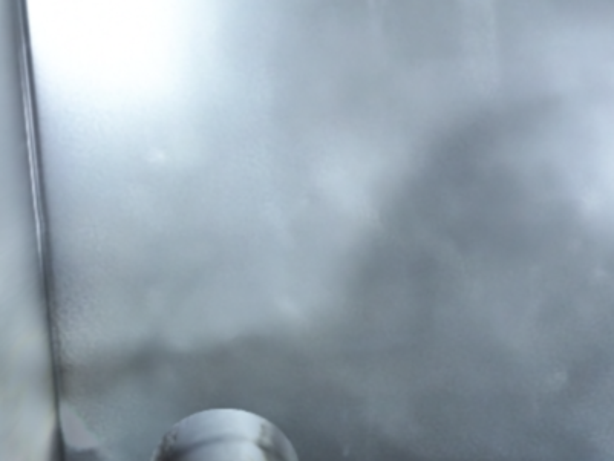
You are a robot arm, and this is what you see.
Operator: Figure out whether the spot at pixel x=352, y=371 or the spot at pixel x=0, y=63 is nearer the camera.
Robot: the spot at pixel x=0, y=63
Operator: Which has the larger depth value, the spot at pixel x=599, y=16 or the spot at pixel x=542, y=330?
Robot: the spot at pixel x=542, y=330
Operator: Next: the spot at pixel x=172, y=431 or the spot at pixel x=199, y=179, which is closer to the camera?
Robot: the spot at pixel x=172, y=431
Operator: Give me the direct distance from the spot at pixel x=527, y=43 to the spot at pixel x=352, y=371.
Robot: 0.12 meters
Operator: In three-dimensional space, how far apart are the spot at pixel x=0, y=63 and the spot at pixel x=542, y=330?
Robot: 0.20 meters
